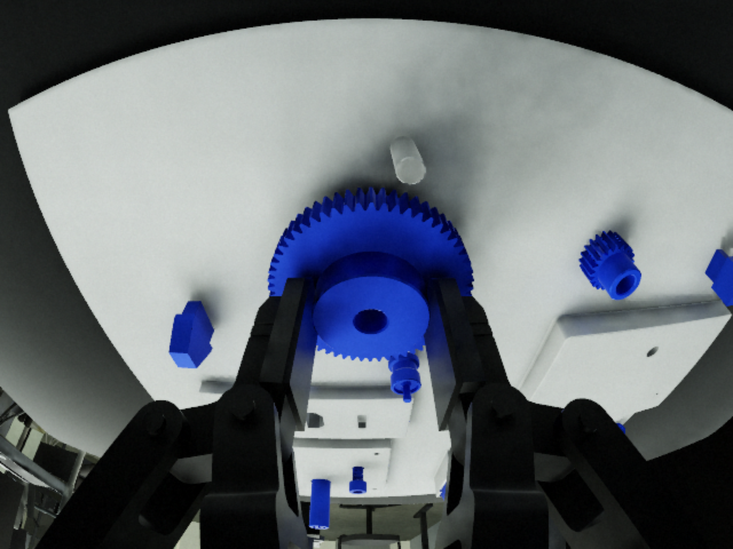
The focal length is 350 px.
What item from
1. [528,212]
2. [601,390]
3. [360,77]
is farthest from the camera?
[601,390]

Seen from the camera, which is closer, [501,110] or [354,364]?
[501,110]

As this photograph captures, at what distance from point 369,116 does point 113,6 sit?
9.6 centimetres

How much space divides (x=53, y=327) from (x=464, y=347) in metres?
0.245

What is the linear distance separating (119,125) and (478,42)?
11.4cm

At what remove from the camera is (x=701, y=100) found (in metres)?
0.077

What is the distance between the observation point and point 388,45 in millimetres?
79

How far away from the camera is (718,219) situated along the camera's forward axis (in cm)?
10.9

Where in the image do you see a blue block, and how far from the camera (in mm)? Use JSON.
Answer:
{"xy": [196, 347], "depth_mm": 126}

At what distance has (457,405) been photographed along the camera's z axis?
0.070 m

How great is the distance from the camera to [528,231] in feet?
0.383

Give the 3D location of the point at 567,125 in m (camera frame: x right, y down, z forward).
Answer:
(0.064, -0.048, 0.091)

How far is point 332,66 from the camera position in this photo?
83 millimetres

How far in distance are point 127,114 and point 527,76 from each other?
0.125m

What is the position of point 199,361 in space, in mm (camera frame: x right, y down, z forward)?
(-68, 36, 128)

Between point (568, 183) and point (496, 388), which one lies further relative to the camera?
point (568, 183)

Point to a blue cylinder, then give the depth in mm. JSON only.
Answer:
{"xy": [323, 516], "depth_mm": 227}

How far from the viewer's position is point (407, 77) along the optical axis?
0.279 ft

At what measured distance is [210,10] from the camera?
0.075m
